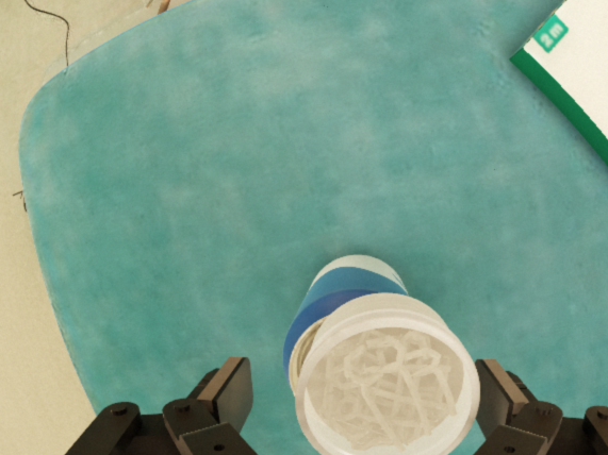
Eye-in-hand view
To center pixel (x=231, y=177) on the tool axis, the gripper moves 3.4 in to the left and 3.3 in up.
The estimated depth of pixel (x=231, y=177) from the camera is 9.7 in.
